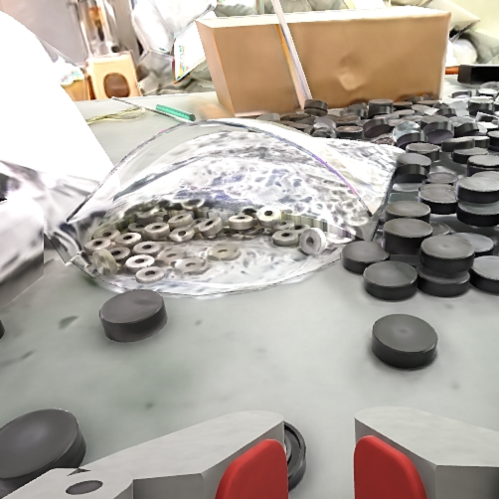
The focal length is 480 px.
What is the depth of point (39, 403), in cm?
22.4
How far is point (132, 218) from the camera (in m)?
0.390
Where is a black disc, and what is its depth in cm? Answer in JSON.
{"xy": [400, 335], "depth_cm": 24.4}
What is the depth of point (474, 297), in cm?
28.9
